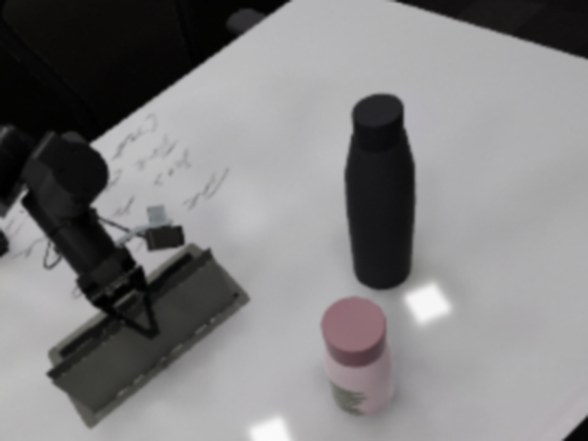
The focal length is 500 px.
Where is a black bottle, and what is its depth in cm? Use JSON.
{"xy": [387, 218], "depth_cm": 52.4}
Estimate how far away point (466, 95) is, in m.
0.786
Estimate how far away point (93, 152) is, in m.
0.489
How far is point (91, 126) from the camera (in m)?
1.260
